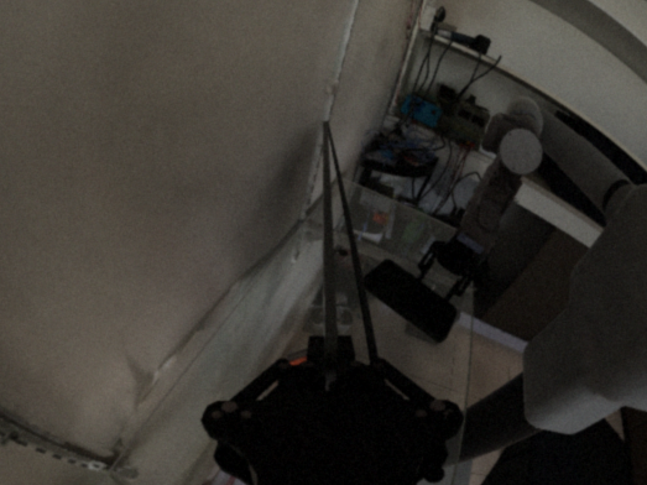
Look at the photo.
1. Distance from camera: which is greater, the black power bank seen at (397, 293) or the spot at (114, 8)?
The black power bank seen at (397, 293) is further.
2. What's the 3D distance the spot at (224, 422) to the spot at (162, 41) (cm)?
Estimated: 18.4 centimetres.
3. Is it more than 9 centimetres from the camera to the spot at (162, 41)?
Yes
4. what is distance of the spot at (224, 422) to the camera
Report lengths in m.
I'd estimate 0.084 metres.
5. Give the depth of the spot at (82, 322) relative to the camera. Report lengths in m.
It's roughly 0.147 metres from the lens.
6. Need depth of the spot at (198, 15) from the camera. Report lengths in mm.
It's roughly 133 millimetres from the lens.
